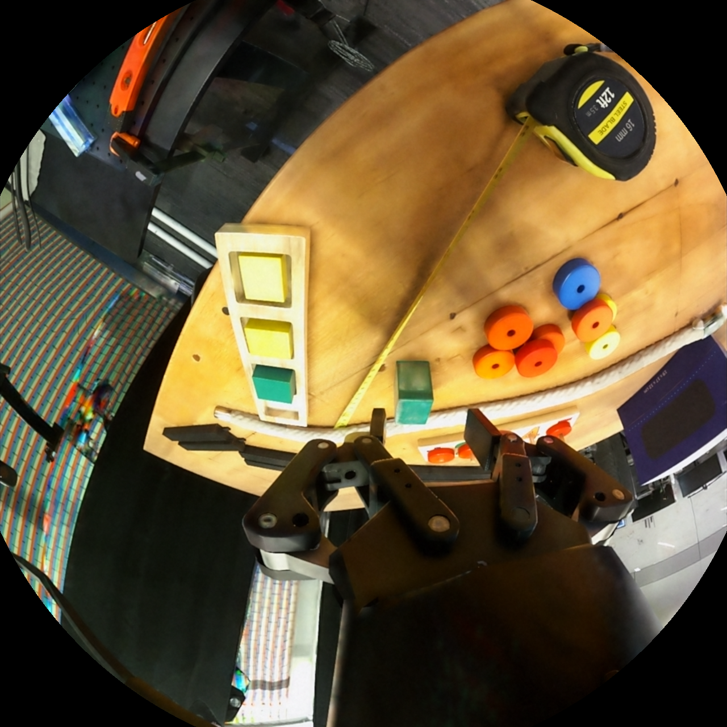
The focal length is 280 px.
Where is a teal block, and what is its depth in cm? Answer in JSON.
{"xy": [418, 401], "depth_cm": 19.9}
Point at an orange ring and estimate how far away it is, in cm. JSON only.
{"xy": [500, 322], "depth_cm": 17.1}
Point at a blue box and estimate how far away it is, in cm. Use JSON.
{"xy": [649, 437], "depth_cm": 21.1}
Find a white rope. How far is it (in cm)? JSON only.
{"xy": [505, 406], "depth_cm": 25.4}
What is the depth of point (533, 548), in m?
0.06
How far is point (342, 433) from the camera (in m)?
0.31
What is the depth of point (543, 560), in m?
0.03
